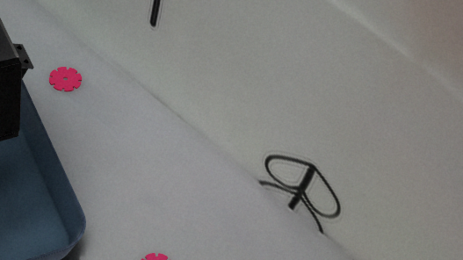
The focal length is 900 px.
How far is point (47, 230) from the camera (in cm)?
81.5
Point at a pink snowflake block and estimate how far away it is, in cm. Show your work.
Pixel: (71, 73)
Opposite edges: (51, 77), (77, 81)
Size in the image = √((77 − 51)² + (81 − 77)²) = 26 px
Actual size ≈ 2.8 cm
Depth = focal length × actual size ÷ size in the image = 900 × 2.8 ÷ 26 = 96.9 cm
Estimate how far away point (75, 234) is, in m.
0.80
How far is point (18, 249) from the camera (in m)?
0.80
